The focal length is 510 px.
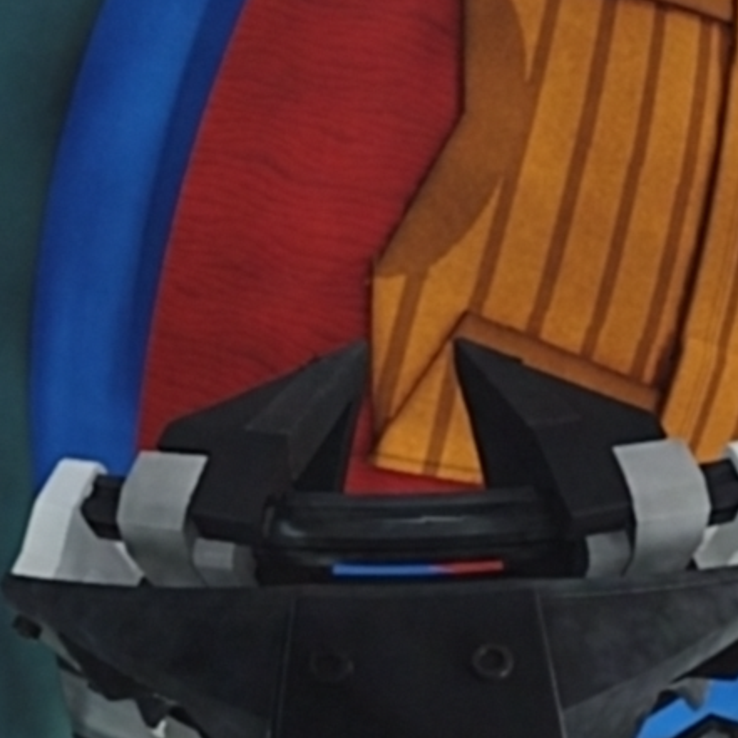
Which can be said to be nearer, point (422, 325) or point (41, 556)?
point (41, 556)

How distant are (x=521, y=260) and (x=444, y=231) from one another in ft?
0.108

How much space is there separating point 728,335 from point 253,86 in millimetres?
238

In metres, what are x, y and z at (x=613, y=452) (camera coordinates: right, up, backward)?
(0.040, -0.015, -0.078)

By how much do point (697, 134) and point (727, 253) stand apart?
0.183 feet

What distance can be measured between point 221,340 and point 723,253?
0.223m

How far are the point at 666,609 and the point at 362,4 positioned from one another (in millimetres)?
229

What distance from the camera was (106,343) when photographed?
0.971ft

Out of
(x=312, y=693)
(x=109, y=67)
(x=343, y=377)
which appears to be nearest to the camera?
(x=312, y=693)

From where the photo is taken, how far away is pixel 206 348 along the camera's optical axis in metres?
0.214

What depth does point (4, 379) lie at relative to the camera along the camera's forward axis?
0.941 ft

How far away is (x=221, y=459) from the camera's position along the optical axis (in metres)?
0.085

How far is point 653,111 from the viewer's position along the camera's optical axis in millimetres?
172

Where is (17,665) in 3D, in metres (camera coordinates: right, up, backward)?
(-0.302, -0.264, -0.314)

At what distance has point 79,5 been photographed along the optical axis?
0.236 meters

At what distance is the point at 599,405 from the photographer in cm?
9.2

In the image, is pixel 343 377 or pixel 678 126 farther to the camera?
pixel 678 126

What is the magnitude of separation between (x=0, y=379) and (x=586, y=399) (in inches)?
13.74

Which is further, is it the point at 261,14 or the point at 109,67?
the point at 109,67

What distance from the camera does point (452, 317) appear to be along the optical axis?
198 mm

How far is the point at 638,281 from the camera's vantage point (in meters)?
0.189

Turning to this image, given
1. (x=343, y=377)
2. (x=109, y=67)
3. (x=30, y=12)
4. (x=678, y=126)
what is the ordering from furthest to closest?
1. (x=109, y=67)
2. (x=30, y=12)
3. (x=678, y=126)
4. (x=343, y=377)

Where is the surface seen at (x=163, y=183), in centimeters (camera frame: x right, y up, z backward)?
(-12.6, 10.5, -27.2)
